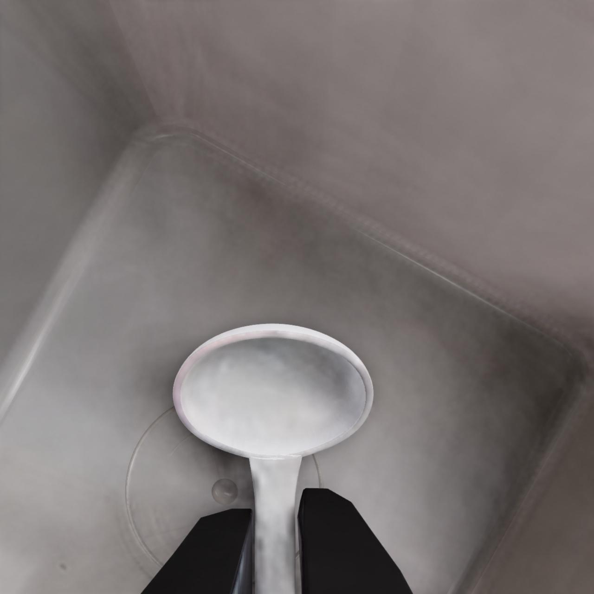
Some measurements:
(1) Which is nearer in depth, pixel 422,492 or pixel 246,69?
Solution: pixel 246,69
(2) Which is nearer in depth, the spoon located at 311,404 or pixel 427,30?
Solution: pixel 427,30
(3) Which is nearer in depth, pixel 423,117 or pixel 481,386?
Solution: pixel 423,117
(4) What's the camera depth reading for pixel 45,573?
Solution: 104 mm
